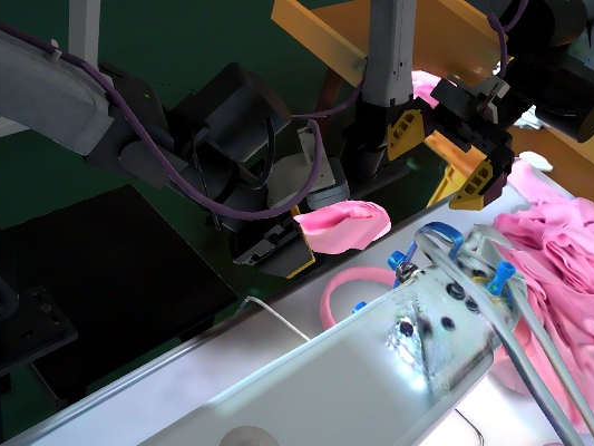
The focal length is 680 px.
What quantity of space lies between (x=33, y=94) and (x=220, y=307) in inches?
30.91

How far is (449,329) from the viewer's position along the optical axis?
58.0 cm

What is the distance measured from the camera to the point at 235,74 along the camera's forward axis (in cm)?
57.1

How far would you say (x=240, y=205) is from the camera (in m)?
0.639

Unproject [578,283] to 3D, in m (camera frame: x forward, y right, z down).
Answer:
(0.933, 0.384, 0.083)

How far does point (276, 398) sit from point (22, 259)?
0.853 m

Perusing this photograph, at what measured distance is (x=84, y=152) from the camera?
1.758 ft

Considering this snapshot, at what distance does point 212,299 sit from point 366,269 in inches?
16.01

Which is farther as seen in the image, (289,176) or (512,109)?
(512,109)

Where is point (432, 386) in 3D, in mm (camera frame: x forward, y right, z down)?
(535, 106, 128)

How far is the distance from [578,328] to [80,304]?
784 mm

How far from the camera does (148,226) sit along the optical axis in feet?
4.361

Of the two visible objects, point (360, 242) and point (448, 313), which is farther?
point (360, 242)

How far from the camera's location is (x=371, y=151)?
102.9 cm

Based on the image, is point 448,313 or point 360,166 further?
point 360,166

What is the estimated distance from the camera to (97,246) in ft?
4.136

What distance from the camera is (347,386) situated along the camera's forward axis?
513 mm
